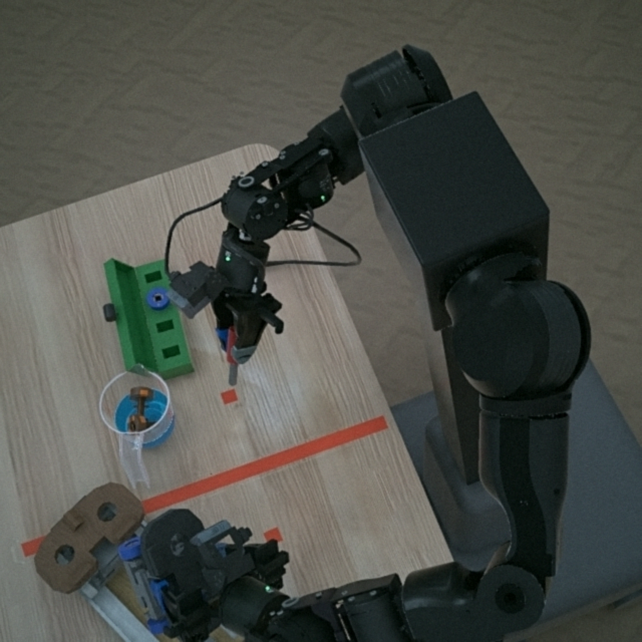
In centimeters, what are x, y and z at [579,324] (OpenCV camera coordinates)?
(22.6, 0.3, 85.0)

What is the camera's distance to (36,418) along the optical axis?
4.435ft

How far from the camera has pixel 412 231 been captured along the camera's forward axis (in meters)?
0.84

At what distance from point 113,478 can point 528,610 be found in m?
0.66

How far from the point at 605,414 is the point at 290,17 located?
4.760 feet

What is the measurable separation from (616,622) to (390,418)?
2.862 ft

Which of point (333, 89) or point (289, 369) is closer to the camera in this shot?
point (289, 369)

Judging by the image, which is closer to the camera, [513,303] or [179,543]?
[513,303]

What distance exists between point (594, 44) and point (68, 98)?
139.5 centimetres

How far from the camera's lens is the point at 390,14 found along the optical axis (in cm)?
263.8

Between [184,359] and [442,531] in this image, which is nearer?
[184,359]

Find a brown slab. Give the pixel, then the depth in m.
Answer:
(86,528), 1.190 m

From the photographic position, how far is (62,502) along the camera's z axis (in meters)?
1.29

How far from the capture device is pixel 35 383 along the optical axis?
4.517 ft

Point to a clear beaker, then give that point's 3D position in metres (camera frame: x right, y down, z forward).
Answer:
(116, 409), at (-0.275, 0.120, 1.308)

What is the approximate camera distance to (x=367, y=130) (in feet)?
3.10

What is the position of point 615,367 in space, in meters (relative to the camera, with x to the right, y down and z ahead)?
(0.643, 0.102, 2.121)

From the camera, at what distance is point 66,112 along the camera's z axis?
257.2 centimetres

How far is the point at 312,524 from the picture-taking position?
1.25 metres
